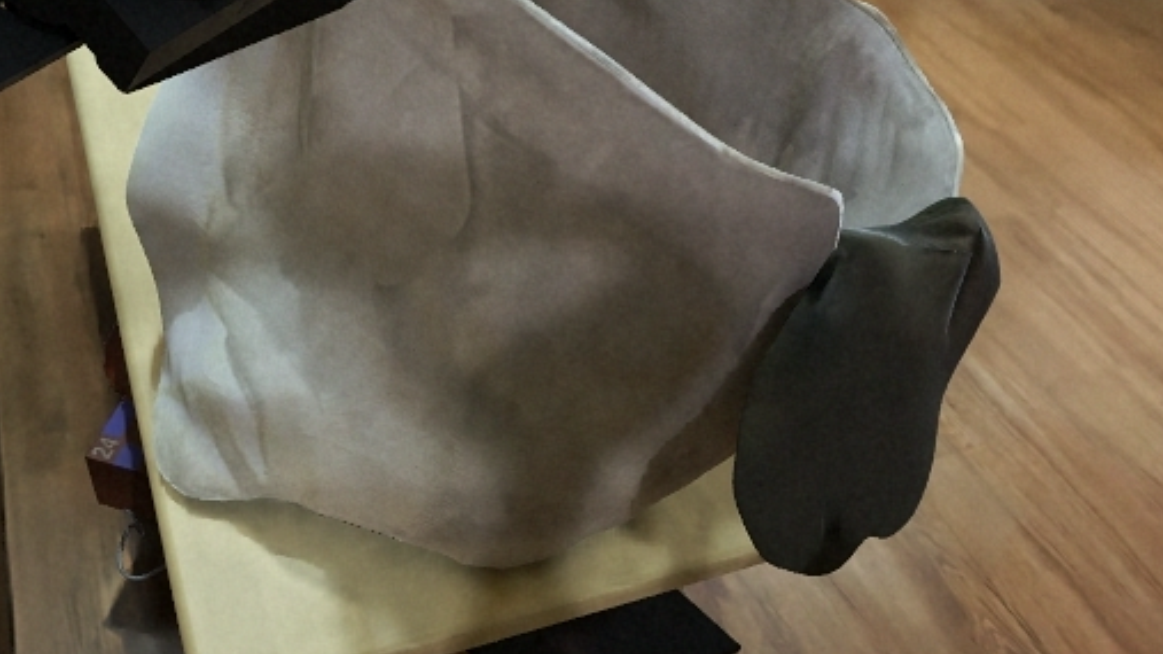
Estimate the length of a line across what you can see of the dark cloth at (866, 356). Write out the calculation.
Actual size ≈ 20.9 cm
Endpoints: (788, 570), (920, 211)
Size in the image = √((920 − 788)² + (570 − 211)²) = 382 px
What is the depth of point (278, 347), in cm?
65.1
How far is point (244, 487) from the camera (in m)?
0.702
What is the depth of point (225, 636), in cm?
65.2
